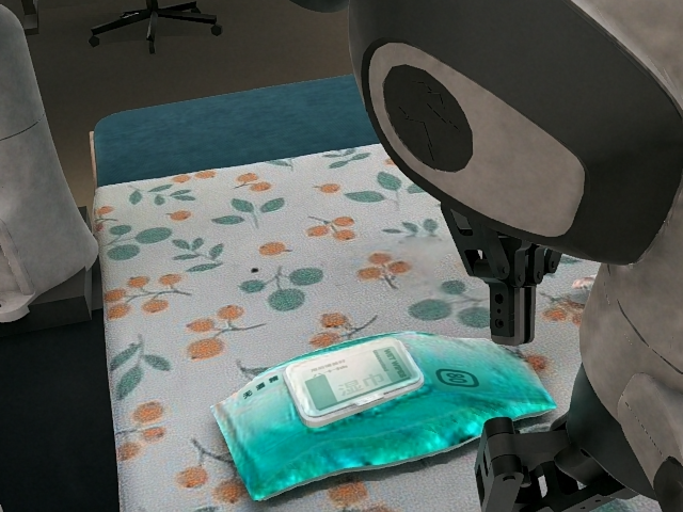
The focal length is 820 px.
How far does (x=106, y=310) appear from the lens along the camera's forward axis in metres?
0.72

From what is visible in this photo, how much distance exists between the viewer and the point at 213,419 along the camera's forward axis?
0.59 metres

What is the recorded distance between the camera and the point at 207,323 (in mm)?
692

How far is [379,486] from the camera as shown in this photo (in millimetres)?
529

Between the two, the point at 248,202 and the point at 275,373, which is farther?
the point at 248,202

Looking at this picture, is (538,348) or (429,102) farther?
(538,348)

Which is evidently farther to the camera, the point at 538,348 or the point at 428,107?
the point at 538,348

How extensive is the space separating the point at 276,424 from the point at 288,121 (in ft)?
1.97

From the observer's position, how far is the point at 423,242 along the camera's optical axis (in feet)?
2.57

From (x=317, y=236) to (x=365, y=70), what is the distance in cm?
58.1

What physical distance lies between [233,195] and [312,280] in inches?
7.74

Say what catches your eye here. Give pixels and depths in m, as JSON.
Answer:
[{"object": "teal wet wipes pack", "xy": [374, 389], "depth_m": 0.549}]

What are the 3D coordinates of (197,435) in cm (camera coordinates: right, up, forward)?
(-10.1, -12.7, 57.8)

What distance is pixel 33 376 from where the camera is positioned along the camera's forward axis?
29.17 inches

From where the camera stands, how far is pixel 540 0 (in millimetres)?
185

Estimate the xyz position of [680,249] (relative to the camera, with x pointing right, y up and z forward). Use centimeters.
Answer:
(8.4, 0.2, 20.3)

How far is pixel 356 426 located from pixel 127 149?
610mm

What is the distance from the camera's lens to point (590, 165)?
0.19 metres
